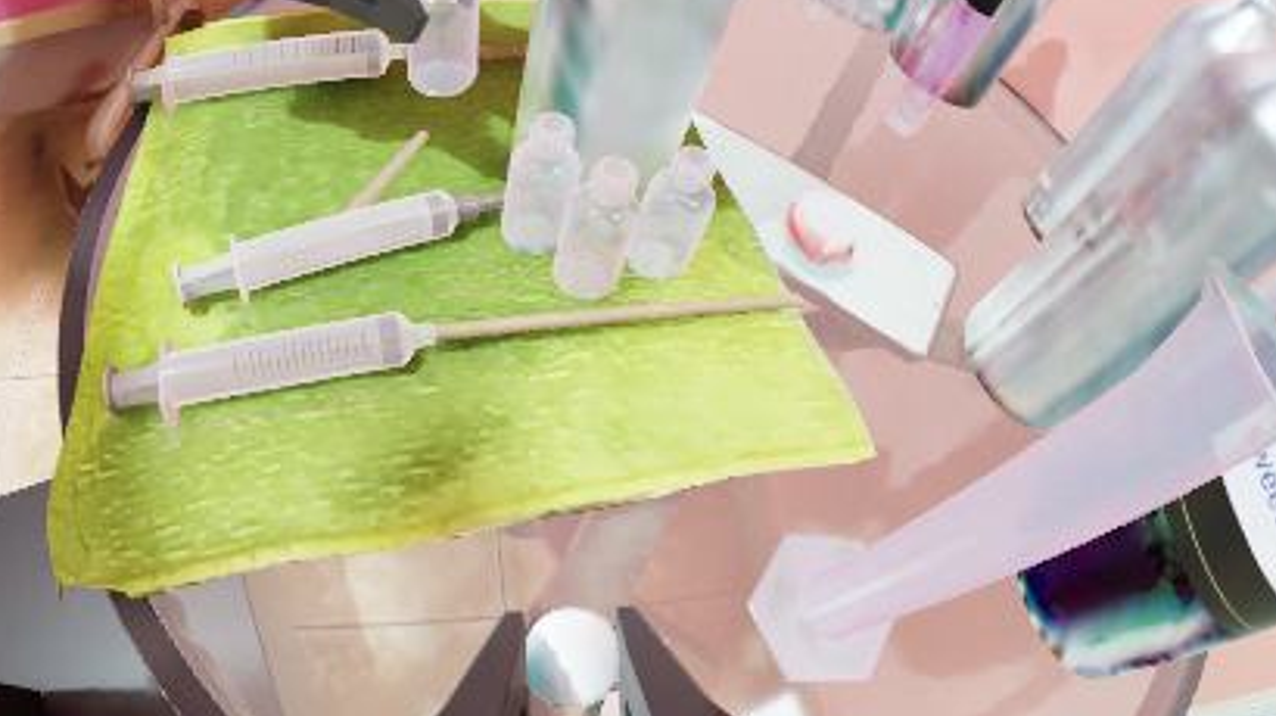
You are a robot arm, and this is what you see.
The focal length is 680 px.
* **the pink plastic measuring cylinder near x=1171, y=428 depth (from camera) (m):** 0.071
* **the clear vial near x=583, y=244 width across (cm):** 2.1
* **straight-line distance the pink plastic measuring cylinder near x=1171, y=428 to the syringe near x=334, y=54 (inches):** 11.9
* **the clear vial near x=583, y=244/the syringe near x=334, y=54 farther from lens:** syringe
